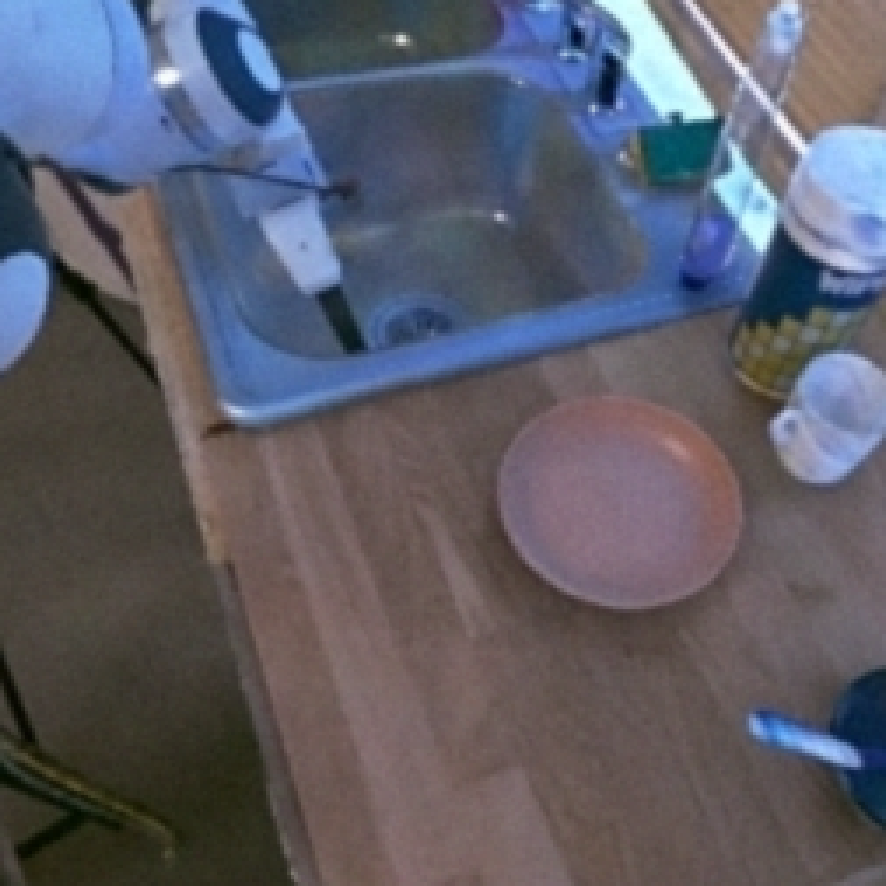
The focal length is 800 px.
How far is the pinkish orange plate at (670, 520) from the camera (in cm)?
65.8
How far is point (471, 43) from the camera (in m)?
1.06
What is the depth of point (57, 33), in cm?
37.1
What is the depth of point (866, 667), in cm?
62.0
